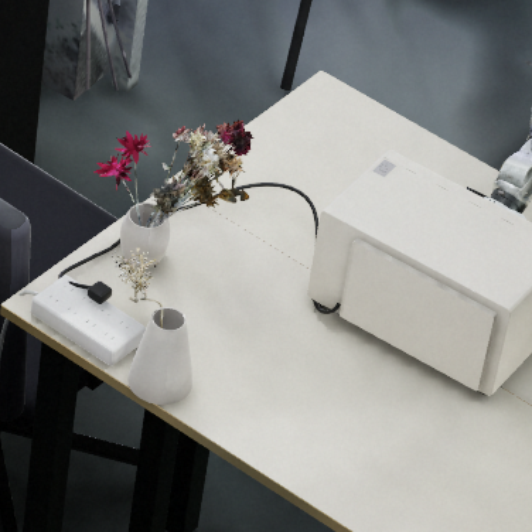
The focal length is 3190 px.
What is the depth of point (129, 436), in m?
5.471
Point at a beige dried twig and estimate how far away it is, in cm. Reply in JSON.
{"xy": [136, 282], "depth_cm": 446.0}
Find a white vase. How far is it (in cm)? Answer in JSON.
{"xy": [154, 381], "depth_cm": 440.4}
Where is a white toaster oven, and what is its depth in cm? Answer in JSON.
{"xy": [413, 248], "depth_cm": 443.7}
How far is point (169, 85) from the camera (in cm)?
617.9
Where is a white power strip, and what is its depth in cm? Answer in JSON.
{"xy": [79, 321], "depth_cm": 448.9}
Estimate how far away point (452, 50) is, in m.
6.336
